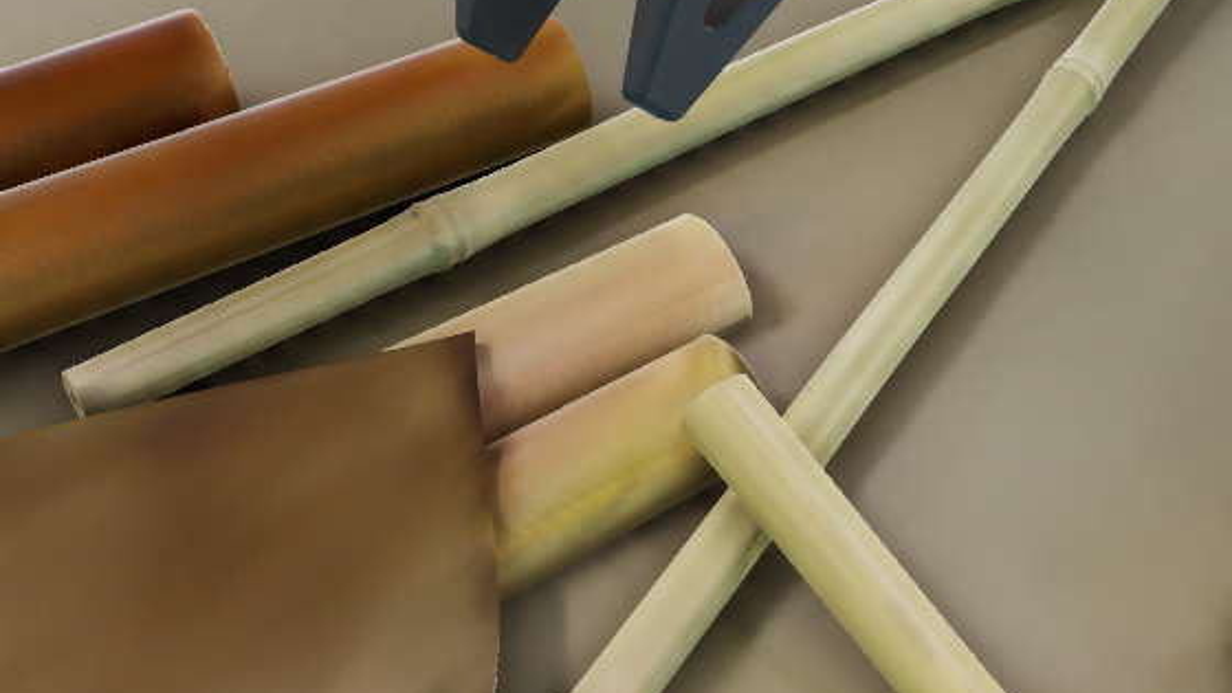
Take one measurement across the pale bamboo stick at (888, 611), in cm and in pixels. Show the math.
True size: about 1.7 cm
Edges: (855, 641), (917, 586)
Apparent size = sqrt((917 - 855)^2 + (641 - 586)^2) = 83 px
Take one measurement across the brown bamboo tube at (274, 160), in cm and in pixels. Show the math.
True size: about 3.4 cm
Edges: (254, 107), (303, 237)
Apparent size = sqrt((303 - 254)^2 + (237 - 107)^2) = 139 px
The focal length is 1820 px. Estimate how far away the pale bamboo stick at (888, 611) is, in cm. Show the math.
Depth = focal length * true size / apparent size = 1820 * 1.7 / 83 = 37.3 cm
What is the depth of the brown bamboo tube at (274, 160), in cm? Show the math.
Depth = focal length * true size / apparent size = 1820 * 3.4 / 139 = 44.5 cm
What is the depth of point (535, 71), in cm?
46.7
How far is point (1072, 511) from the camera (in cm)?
43.1
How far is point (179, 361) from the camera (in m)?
0.414
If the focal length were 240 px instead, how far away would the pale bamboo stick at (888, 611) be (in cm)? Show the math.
Depth = focal length * true size / apparent size = 240 * 1.7 / 83 = 4.9 cm
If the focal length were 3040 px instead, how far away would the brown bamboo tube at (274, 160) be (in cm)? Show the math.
Depth = focal length * true size / apparent size = 3040 * 3.4 / 139 = 74.4 cm
